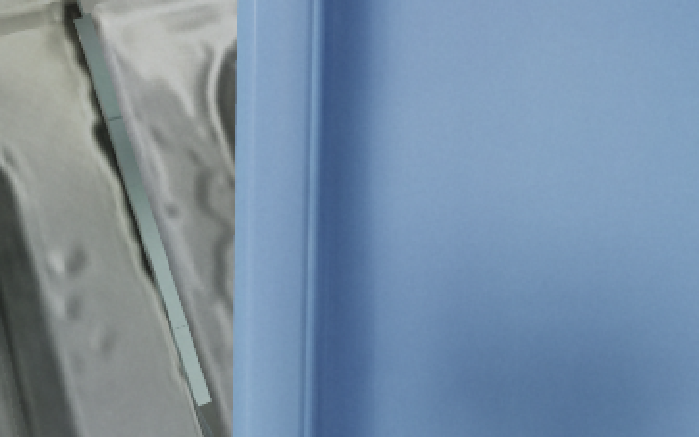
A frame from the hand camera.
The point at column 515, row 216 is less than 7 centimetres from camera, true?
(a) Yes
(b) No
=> b
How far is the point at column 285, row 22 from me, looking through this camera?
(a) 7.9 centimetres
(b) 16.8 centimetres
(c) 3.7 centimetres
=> a
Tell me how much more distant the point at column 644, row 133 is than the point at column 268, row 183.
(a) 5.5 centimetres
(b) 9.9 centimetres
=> a
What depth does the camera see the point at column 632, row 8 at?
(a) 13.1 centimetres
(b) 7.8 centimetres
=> a
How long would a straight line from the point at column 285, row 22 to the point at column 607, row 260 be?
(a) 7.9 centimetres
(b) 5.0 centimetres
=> a
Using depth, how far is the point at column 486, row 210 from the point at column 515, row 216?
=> 0.5 centimetres
